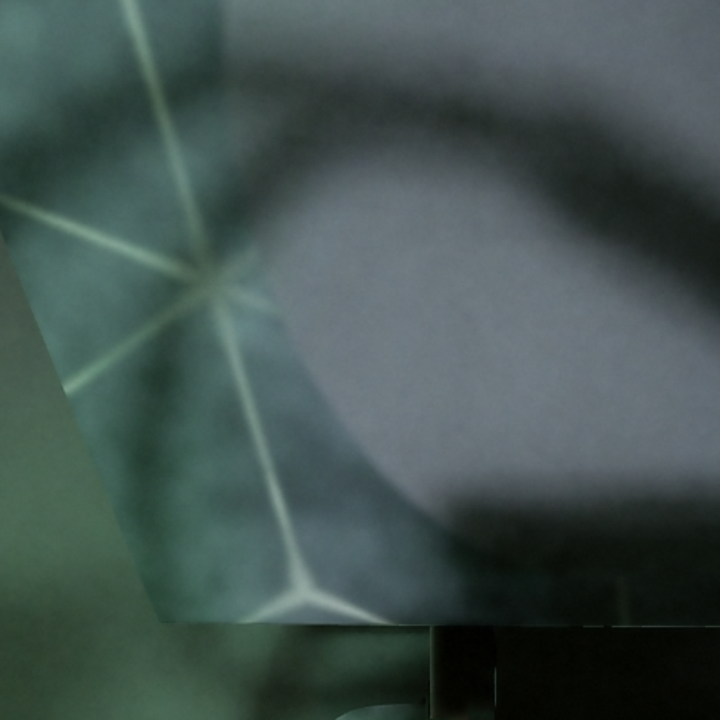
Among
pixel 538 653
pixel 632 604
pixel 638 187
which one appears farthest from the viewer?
pixel 538 653

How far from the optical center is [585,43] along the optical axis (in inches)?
3.89

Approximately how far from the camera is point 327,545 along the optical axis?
0.446ft

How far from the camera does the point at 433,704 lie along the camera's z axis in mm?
133

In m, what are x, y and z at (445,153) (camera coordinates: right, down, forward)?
(0.007, -0.018, 0.107)

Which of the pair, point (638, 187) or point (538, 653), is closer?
point (638, 187)

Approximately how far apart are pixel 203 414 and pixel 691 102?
5.8 cm

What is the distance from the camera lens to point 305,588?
0.461 ft

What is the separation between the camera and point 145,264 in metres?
0.12

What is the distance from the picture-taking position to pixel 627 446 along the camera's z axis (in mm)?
120

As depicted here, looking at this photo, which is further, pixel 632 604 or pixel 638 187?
pixel 632 604

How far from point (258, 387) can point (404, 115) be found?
0.03 m

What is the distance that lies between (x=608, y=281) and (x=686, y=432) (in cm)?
1.8

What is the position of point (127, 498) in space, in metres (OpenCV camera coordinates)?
(-0.026, 0.016, 0.138)

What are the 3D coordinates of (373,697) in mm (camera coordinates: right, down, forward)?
(2, 51, 181)

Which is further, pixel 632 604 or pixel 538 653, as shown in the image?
pixel 538 653

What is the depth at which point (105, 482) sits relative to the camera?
0.14 metres

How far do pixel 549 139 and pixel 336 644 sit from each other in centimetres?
10.8

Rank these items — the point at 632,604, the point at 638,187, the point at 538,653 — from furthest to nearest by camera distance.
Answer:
the point at 538,653 > the point at 632,604 > the point at 638,187

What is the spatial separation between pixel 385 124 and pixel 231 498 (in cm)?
4.8

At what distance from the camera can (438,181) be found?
0.11 meters

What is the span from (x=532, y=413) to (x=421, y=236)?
2.2 centimetres

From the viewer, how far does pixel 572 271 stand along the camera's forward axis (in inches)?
4.35
